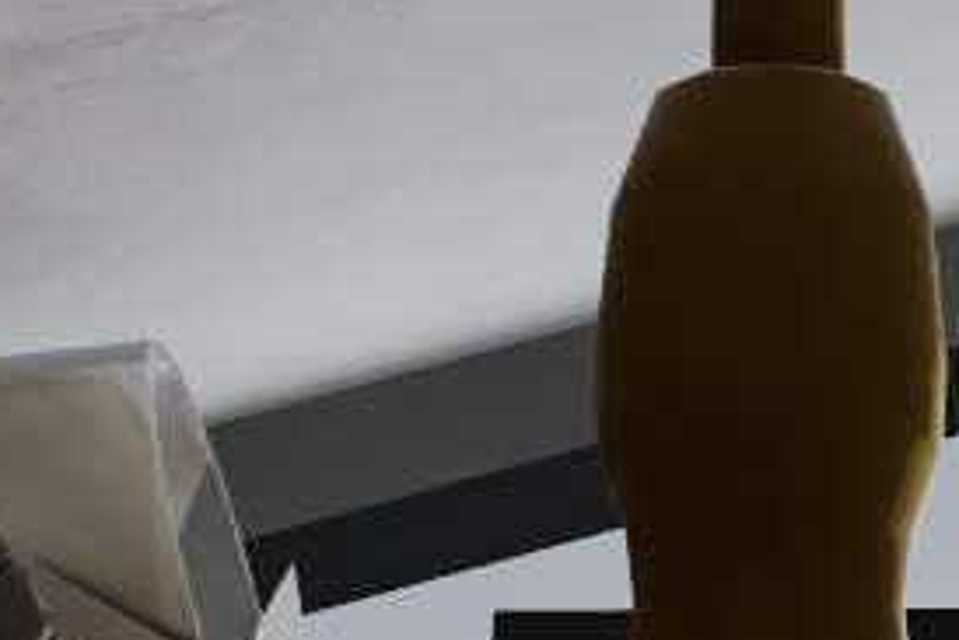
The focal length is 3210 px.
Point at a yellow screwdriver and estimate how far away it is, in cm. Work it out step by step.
Location: (764, 204)
Edge pixels: (606, 244), (934, 246)
Span in pixels = √((934 - 606)² + (246 - 244)²) = 328 px
Physical span ≈ 1.6 cm
Distance from the camera = focal length · physical span / span in pixels = 3210 · 1.6 / 328 = 15.7 cm
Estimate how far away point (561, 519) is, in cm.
181.9
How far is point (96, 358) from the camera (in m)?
0.684
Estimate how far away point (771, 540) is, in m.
0.149
